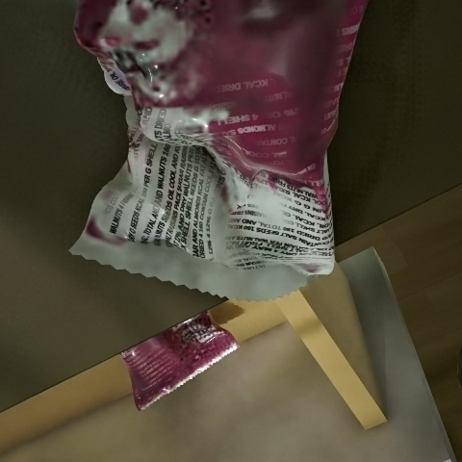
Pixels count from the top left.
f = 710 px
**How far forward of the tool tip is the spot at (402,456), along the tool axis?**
about 13.8 cm

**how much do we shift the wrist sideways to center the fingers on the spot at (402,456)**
9.4 cm to the right

